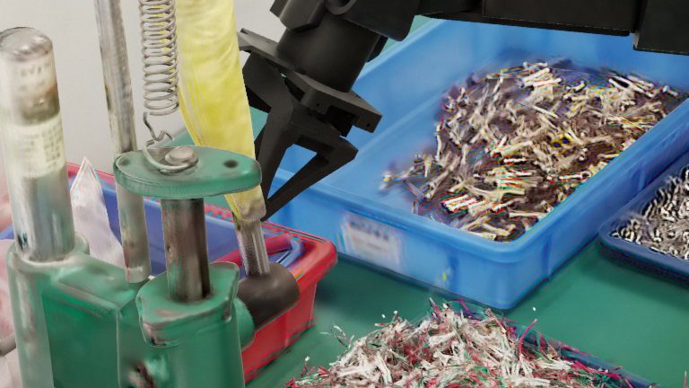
**Question:** closer one? the spot at (223, 268) / the spot at (301, 265)
**Answer:** spot at (223, 268)

**Question:** Quick check: how far is the spot at (223, 268) from the spot at (638, 165), in m? Just the number.
**Answer:** 0.59

**Question:** How far back from the lens is the spot at (555, 42), in m? Just the number.
**Answer:** 2.07

**Question:** Which is closer: the spot at (665, 83), the spot at (146, 239)?
**Answer:** spot at (146, 239)

**Question:** please estimate depth for the spot at (488, 64)
Use m. Just the number.
**Answer:** 2.07

**Question:** What's the camera's distance to the spot at (638, 165), in m? Just the number.
**Answer:** 1.86

